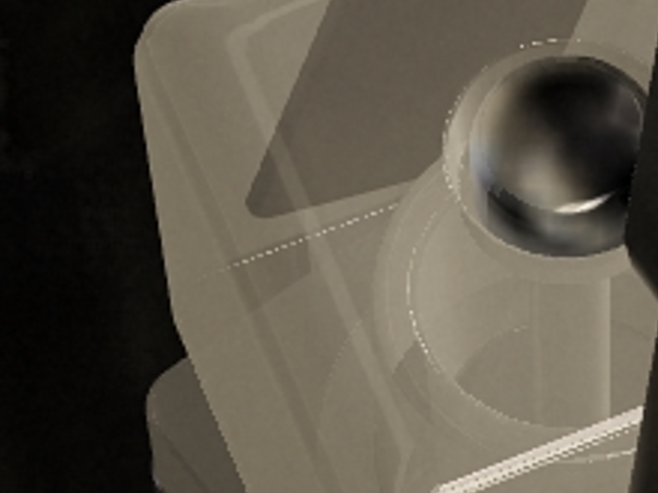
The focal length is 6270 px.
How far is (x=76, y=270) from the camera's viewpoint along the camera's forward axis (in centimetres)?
53.2

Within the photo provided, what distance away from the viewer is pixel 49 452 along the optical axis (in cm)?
56.5

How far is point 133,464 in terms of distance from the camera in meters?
0.574

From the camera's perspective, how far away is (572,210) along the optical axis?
0.410 m
